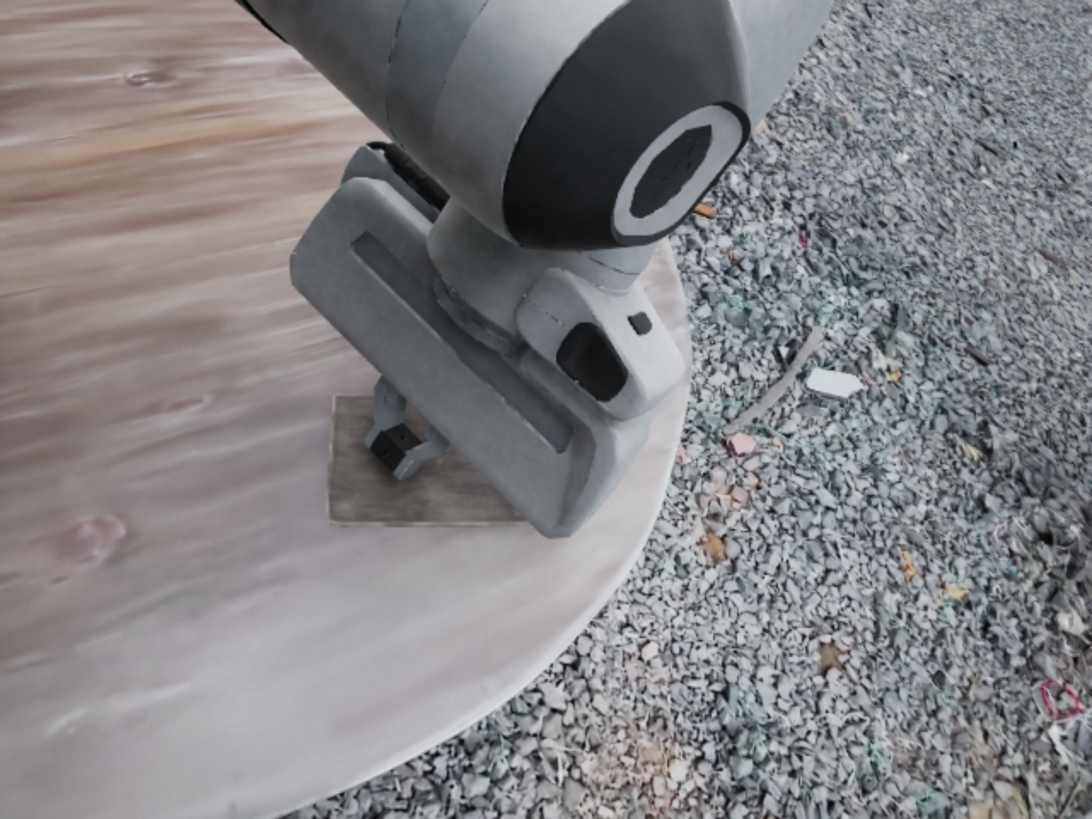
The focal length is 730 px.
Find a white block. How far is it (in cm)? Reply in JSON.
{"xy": [814, 384], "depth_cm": 118.0}
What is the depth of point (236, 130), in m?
0.487
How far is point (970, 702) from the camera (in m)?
0.998
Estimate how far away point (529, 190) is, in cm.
19.1
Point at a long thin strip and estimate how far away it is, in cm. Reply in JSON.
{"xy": [816, 336], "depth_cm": 122.6}
